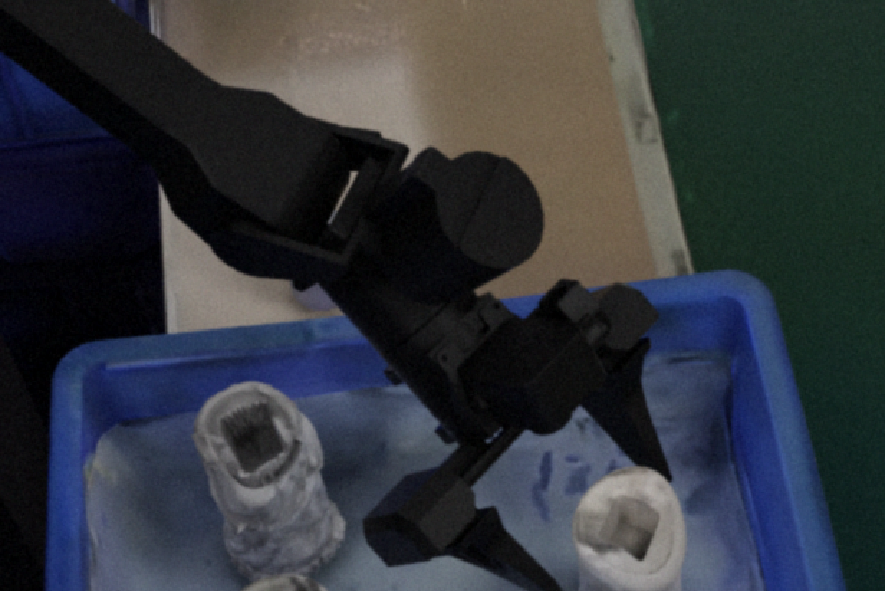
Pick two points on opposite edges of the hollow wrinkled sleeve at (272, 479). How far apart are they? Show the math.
Real size ~ 5.9 cm
Edge pixels: (214, 497), (322, 464)
Apparent size = sqrt((322 - 214)**2 + (497 - 464)**2) = 113 px
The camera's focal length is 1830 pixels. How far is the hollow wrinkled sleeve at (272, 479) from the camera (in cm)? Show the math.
Depth = focal length * real size / apparent size = 1830 * 5.9 / 113 = 95.5 cm
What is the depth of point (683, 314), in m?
1.047
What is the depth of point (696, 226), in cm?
120.5
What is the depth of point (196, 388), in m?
1.047
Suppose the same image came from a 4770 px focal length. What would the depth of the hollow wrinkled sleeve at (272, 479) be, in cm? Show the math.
Depth = focal length * real size / apparent size = 4770 * 5.9 / 113 = 249.1 cm
